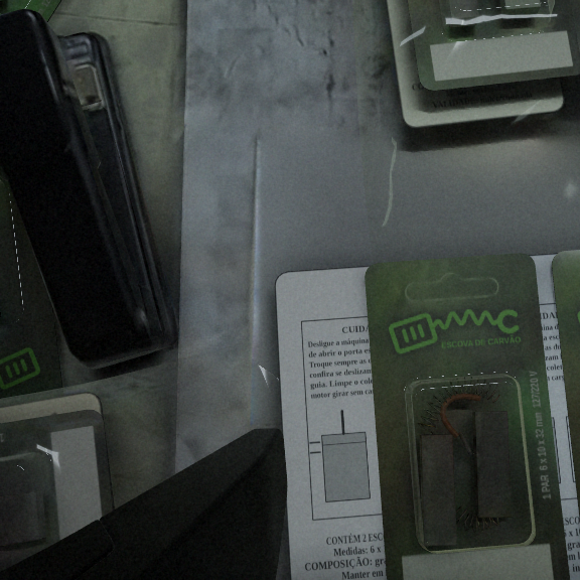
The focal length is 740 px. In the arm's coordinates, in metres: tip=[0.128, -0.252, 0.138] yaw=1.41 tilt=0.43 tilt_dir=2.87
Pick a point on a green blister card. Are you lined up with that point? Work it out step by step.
Green blister card: pixel (442, 483)
Going straight down, the gripper lands at: (413, 432)
Offset right in the image ≈ 0.007 m
Offset up in the image ≈ -0.015 m
Image right, in the arm's axes = (cos(yaw), sin(yaw)) = (cos(1.41), sin(1.41)) = (0.160, 0.987)
Image up, in the arm's axes = (-sin(yaw), cos(yaw)) = (-0.987, 0.160)
Move = offset right × image right + offset up × image up = 0.007 × (0.160, 0.987) + (-0.015) × (-0.987, 0.160) = (0.016, 0.005) m
New position = tip + move = (0.128, -0.252) + (0.016, 0.005) = (0.144, -0.247) m
Distance to move = √(0.016² + 0.005²) = 0.017 m
Lined up (within 0.02 m)? 0.017 < 0.02, so yes
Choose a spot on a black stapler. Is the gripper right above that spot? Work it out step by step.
Black stapler: pixel (105, 215)
Going straight down, the gripper lands at: (413, 432)
Offset right in the image ≈ -0.090 m
Offset up in the image ≈ 0.066 m
Image right, in the arm's axes = (cos(yaw), sin(yaw)) = (cos(1.41), sin(1.41)) = (0.160, 0.987)
Image up, in the arm's axes = (-sin(yaw), cos(yaw)) = (-0.987, 0.160)
Move = offset right × image right + offset up × image up = -0.090 × (0.160, 0.987) + 0.066 × (-0.987, 0.160) = (-0.080, -0.078) m
New position = tip + move = (0.128, -0.252) + (-0.080, -0.078) = (0.048, -0.330) m
Distance to move = √((-0.080)² + (-0.078)²) = 0.112 m
Lined up (within 0.02 m)? 0.112 ≥ 0.02, so no
